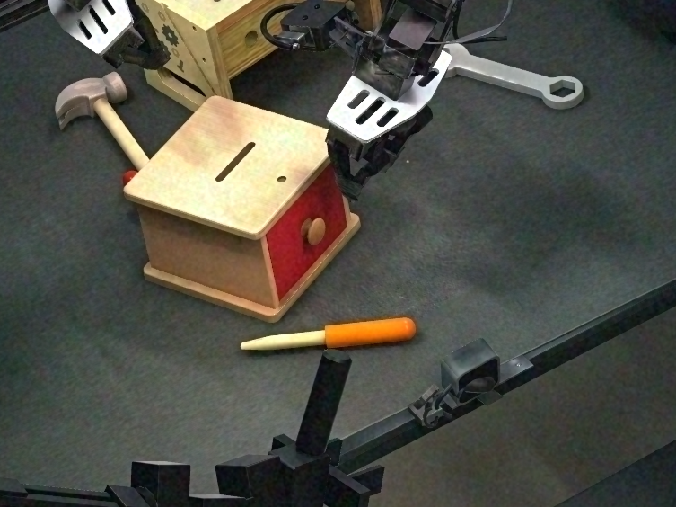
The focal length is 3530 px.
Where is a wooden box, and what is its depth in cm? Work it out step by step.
Position in the image: (238, 219)
Endpoints: (170, 289), (314, 125)
Apparent size = √((314 − 170)² + (289 − 125)²) = 218 px
Physical size ≈ 19.7 cm
Distance = focal length × physical size ÷ apparent size = 3530 × 19.7 ÷ 218 = 319.0 cm
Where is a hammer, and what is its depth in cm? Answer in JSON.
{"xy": [83, 104], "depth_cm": 338.8}
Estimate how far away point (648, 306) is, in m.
3.092
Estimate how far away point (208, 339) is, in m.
3.132
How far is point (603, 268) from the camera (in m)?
3.123
